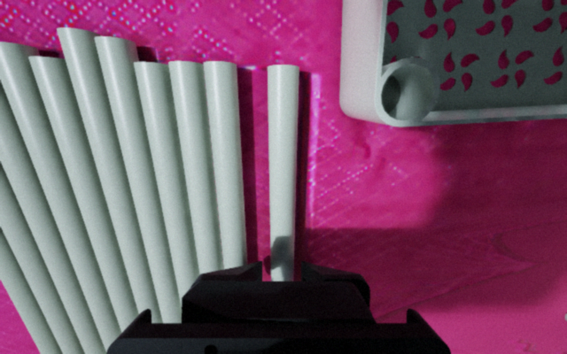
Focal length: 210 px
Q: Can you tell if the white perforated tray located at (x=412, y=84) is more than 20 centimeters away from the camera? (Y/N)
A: N.
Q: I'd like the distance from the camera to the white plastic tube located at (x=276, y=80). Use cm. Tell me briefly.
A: Its depth is about 11.2 centimeters.
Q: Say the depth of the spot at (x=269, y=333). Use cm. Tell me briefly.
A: The depth is 6.4 centimeters.
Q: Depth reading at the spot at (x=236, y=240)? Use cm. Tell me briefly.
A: About 14.5 centimeters.
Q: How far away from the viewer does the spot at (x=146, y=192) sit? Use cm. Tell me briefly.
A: I'd estimate 13.3 centimeters.
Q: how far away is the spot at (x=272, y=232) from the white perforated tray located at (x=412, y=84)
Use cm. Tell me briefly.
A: ~11.4 centimeters
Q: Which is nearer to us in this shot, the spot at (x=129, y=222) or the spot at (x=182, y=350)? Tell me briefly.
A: The spot at (x=182, y=350), by the look of it.
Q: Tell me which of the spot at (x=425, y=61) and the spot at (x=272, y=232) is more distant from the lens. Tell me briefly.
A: The farther one is the spot at (x=272, y=232).
